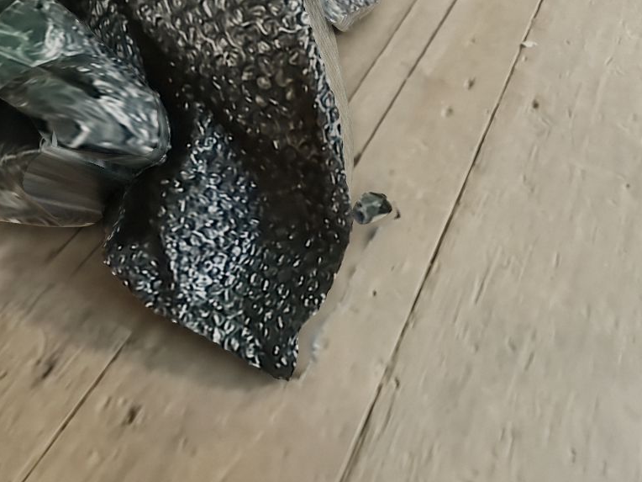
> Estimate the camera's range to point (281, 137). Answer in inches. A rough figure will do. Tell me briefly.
Depth: 14 inches.
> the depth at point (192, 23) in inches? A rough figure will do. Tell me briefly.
The depth is 12 inches.
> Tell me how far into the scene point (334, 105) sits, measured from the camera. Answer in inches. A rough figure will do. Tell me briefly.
Depth: 13 inches.
